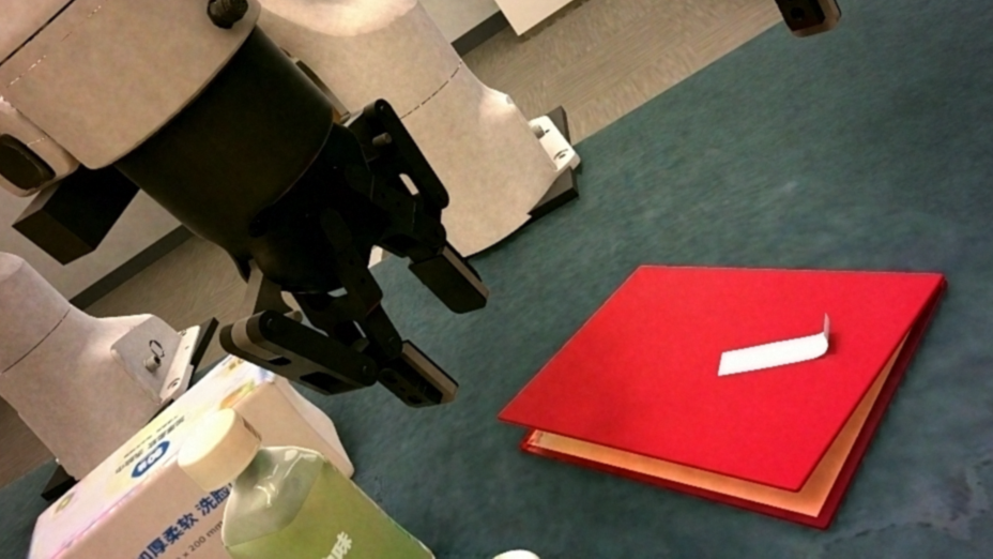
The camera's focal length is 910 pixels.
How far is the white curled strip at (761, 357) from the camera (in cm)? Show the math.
Actual size ≈ 6.4 cm
Opposite edges: (718, 375), (829, 331)
Size in pixels = √((829 − 718)² + (375 − 331)²) = 119 px
Distance = focal length × actual size / size in pixels = 910 × 6.4 / 119 = 48.9 cm
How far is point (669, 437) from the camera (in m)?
0.466
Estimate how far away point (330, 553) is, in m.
0.470
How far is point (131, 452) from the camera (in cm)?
66.6
